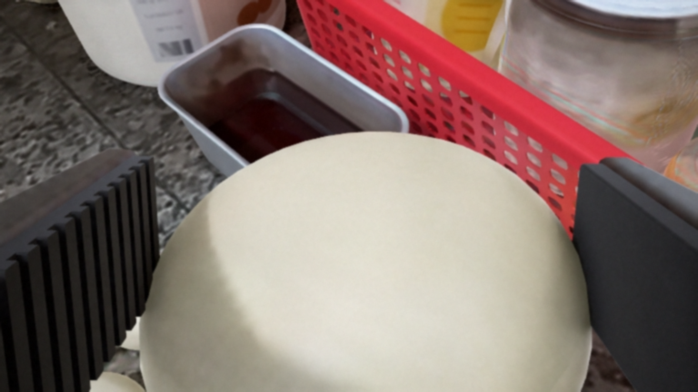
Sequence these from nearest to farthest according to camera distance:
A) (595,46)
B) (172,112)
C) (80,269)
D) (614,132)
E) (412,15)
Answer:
(80,269) → (595,46) → (614,132) → (412,15) → (172,112)

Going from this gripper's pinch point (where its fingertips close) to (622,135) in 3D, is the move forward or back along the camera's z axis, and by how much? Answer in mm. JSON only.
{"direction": "forward", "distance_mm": 256}

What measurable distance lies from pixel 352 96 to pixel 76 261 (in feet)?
1.147

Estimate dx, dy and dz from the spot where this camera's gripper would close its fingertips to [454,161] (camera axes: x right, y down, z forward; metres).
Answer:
(0.012, -0.007, -0.012)

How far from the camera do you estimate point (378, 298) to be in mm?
83

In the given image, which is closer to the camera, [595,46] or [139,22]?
[595,46]

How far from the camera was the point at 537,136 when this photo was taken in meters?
0.316

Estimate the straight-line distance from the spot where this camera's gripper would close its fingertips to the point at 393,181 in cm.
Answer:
1.8

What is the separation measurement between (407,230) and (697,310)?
0.111 feet

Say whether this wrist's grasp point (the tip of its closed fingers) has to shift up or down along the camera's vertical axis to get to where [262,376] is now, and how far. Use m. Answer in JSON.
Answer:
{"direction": "down", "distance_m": 0.018}

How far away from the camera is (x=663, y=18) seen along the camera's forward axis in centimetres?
30.9

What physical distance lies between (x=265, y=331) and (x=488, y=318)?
0.086 feet

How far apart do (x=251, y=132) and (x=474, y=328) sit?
385mm

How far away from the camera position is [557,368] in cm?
8.8

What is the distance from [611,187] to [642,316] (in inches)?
0.71

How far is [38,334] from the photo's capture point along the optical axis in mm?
67

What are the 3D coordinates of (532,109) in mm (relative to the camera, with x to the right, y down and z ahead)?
(81, -38, 315)

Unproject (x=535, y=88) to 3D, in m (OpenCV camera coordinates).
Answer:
(0.097, -0.056, 0.372)

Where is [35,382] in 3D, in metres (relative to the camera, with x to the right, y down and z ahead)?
(-0.030, 0.018, 0.068)

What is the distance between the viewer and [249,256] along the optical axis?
0.295ft

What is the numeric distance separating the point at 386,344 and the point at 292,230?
1.9 cm

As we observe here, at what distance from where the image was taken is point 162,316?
0.095 metres

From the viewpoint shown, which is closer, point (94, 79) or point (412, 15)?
point (412, 15)

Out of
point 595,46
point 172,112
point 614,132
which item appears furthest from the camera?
point 172,112

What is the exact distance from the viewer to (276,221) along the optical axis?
9.2 cm

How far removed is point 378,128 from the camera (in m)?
0.413

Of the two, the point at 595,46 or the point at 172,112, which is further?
the point at 172,112
